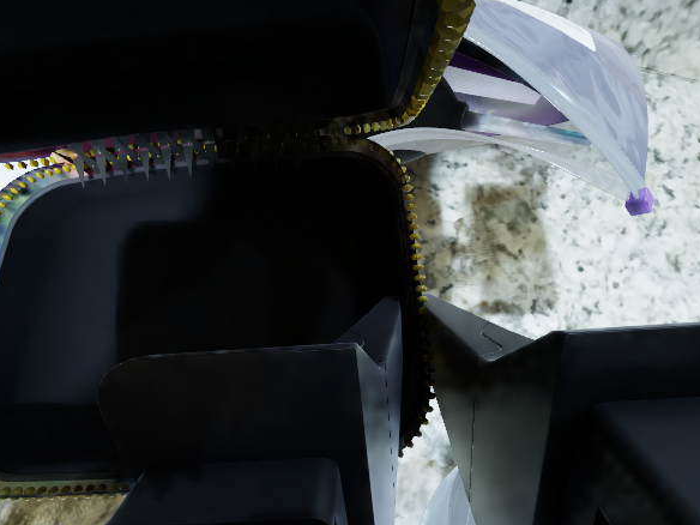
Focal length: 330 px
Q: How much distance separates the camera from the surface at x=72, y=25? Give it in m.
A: 0.091 meters
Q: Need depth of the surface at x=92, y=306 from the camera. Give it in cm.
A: 13.4 centimeters
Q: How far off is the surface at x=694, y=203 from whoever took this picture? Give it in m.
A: 0.174 meters
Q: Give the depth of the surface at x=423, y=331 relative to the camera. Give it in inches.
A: 3.4 inches
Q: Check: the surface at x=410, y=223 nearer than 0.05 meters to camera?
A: no
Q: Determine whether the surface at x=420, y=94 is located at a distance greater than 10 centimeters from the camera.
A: no
